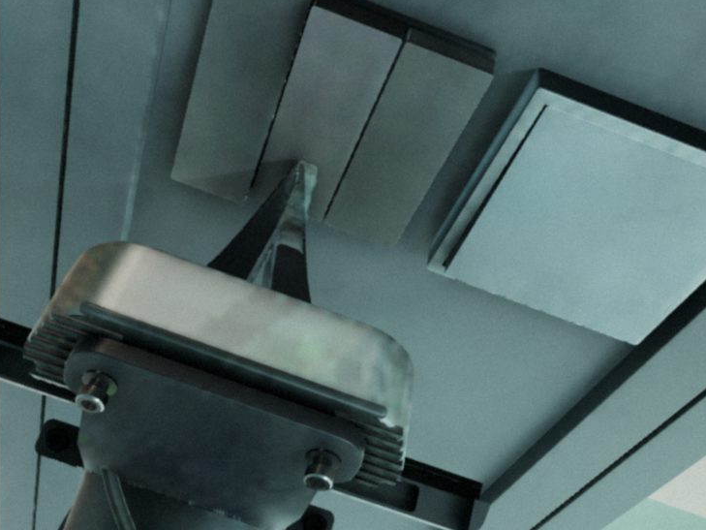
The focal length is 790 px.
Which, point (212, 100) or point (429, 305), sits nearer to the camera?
point (212, 100)

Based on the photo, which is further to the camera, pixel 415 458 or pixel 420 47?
pixel 415 458

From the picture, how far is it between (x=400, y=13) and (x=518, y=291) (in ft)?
0.354

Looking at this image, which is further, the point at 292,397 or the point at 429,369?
the point at 429,369

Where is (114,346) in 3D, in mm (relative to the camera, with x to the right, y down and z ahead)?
(-44, 15, 145)

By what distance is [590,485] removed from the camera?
0.379m

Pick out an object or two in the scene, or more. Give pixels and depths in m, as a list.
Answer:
- wide rocker (601, 195): 0.253 m

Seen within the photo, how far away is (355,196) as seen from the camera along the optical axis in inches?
10.85

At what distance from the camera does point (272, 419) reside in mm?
147

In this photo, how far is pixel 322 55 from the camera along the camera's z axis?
0.766 feet

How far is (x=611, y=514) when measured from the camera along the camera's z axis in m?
0.392

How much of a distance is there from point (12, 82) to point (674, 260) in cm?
23.1

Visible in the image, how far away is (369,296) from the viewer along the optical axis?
1.066 ft

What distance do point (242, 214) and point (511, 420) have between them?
6.35 inches

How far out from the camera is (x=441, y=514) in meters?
0.242

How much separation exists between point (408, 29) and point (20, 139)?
148mm

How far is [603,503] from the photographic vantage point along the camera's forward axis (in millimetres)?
386

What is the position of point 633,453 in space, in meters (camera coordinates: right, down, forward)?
(0.122, 0.082, 0.353)
